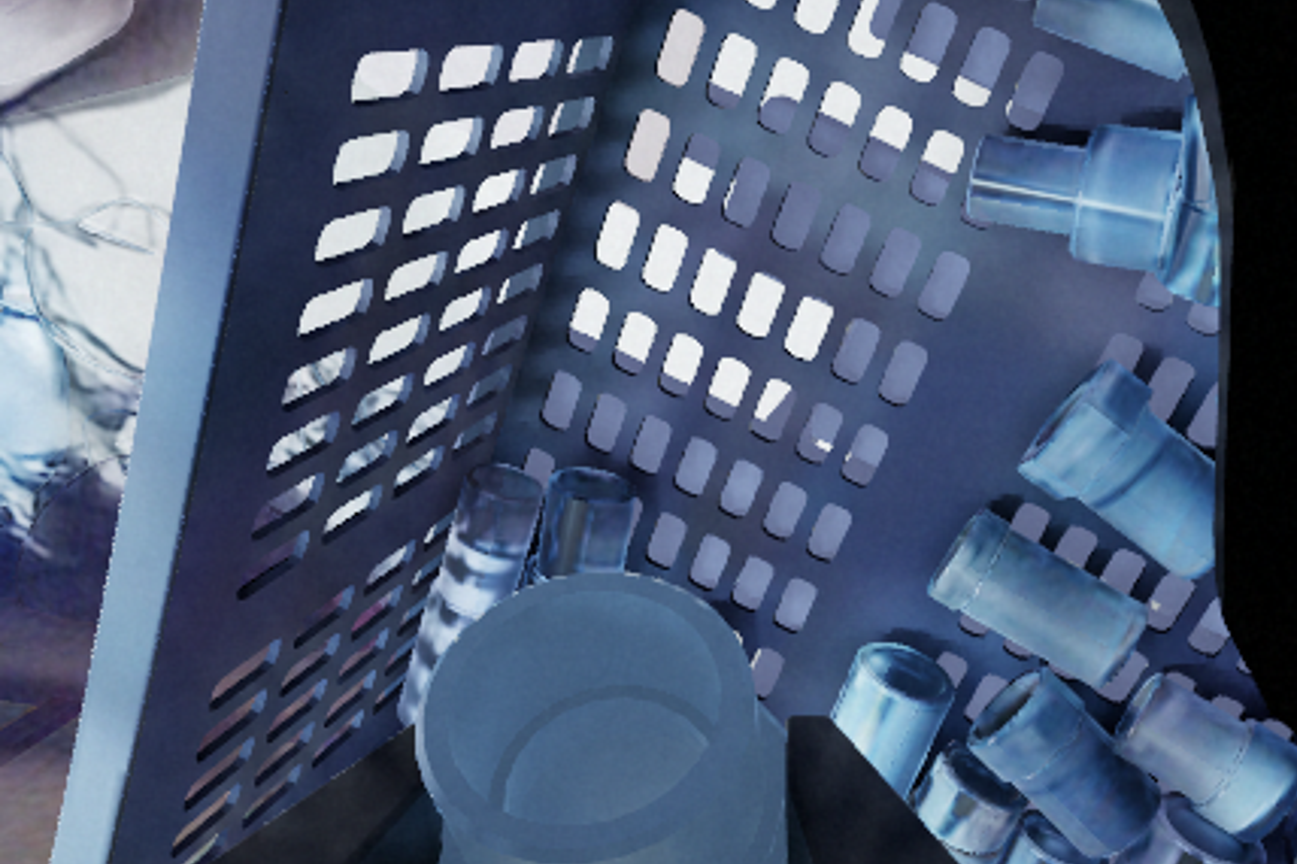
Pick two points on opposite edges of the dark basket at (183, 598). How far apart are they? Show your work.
Actual size ≈ 27.5 cm
Opposite edges: (127, 474), (1202, 330)
Size in the image = sqrt((1202 - 127)^2 + (474 - 330)^2) = 1085 px
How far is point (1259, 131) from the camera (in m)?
0.02
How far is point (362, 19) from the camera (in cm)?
24.9
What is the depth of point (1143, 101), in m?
0.35
